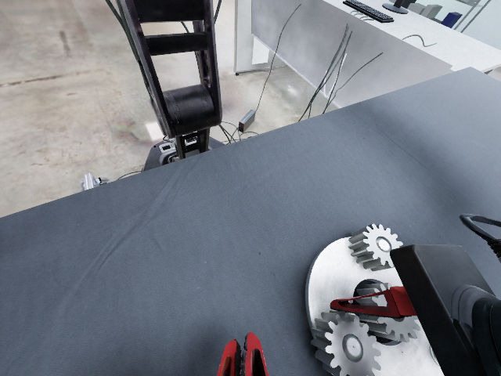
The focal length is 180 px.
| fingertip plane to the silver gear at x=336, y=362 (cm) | 3.0 |
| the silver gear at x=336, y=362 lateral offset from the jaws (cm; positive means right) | 6.3 |
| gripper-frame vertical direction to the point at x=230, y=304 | down |
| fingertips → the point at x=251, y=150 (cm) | 21.7 |
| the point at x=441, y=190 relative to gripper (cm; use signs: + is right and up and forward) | 28.9, 8.3, 17.0 |
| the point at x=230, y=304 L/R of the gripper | left |
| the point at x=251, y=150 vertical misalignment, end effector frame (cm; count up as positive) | 14.2 |
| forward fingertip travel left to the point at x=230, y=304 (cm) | 6.8 |
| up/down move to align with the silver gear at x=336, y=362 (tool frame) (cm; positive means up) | -3.9 |
